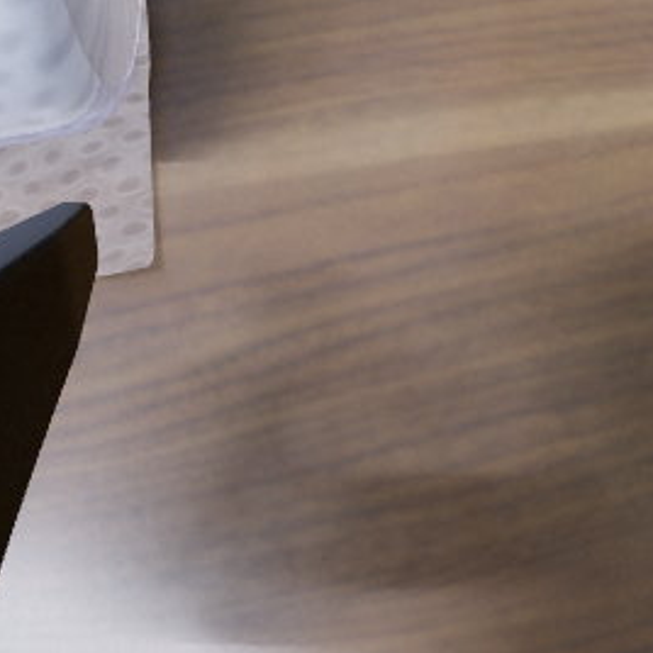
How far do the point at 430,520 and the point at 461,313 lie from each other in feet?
0.161

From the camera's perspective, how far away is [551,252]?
0.185m

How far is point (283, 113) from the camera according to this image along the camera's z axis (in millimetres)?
194

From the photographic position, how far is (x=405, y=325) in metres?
0.181

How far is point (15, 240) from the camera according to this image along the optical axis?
8.9 cm

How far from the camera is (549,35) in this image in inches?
7.90

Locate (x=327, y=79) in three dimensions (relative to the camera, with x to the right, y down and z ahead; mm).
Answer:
(0, -65, 197)

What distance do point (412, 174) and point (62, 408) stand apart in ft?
0.339

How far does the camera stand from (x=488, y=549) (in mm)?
168

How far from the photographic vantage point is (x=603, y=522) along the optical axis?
169 mm

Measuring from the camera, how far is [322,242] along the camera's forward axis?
18.6 cm

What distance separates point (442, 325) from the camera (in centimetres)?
18.0

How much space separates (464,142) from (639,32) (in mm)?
68

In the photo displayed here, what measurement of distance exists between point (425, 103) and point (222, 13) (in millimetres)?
63

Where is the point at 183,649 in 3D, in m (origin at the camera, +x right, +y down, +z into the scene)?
(-0.031, 0.073, 0.162)

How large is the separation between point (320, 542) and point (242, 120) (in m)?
0.106

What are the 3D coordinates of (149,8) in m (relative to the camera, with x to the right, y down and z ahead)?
(-0.051, -0.089, 0.203)
